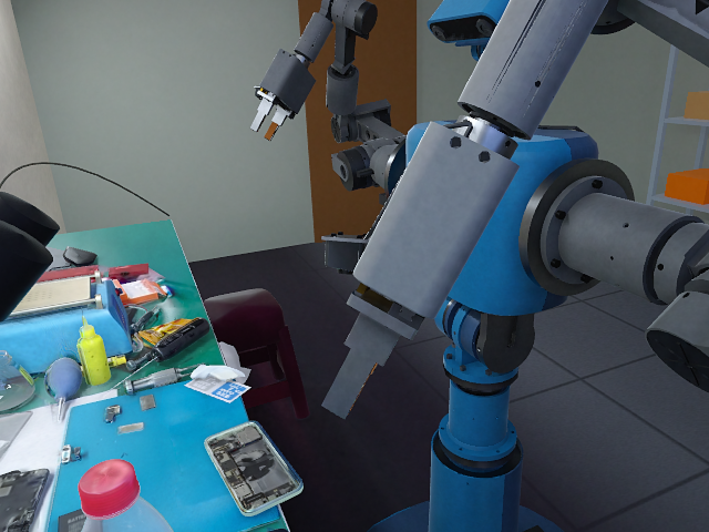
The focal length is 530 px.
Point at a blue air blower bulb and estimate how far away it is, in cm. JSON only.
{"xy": [58, 388], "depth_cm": 77.2}
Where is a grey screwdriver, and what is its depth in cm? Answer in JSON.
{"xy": [170, 379], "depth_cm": 81.4}
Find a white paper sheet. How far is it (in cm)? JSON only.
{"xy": [42, 432], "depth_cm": 71.6}
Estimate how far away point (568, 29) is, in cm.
27.0
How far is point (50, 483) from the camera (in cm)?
62.6
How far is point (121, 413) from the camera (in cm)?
74.6
